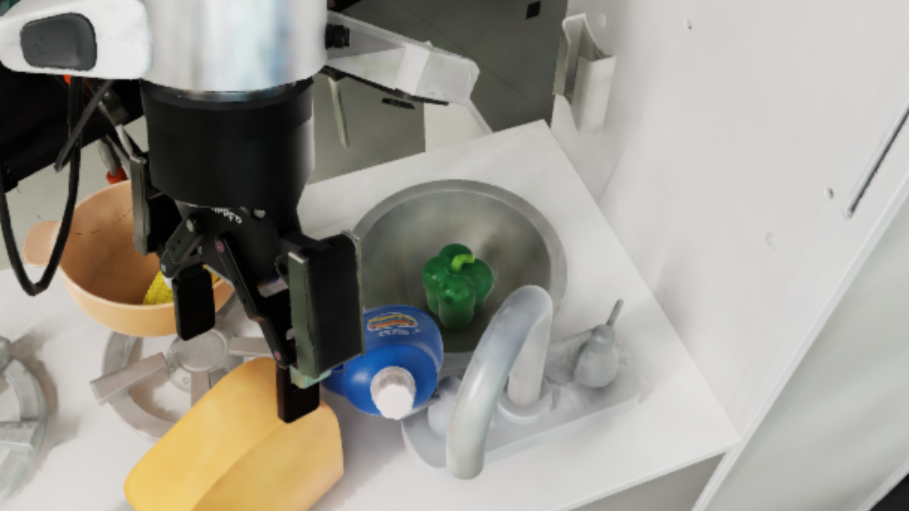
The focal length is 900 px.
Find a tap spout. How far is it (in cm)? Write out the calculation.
Location: (514, 357)
Edge pixels: (459, 479), (543, 290)
Span in pixels = sqrt((543 - 459)**2 + (479 - 290)**2) = 207 px
True span ~ 10.6 cm
Depth = focal length * true span / span in pixels = 900 * 10.6 / 207 = 46.1 cm
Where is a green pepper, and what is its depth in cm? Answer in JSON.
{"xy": [454, 296], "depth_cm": 63.8}
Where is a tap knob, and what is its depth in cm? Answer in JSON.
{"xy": [602, 338], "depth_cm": 53.7}
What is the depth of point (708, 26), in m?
0.470
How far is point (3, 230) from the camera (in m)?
0.368
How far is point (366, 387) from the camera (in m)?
0.500
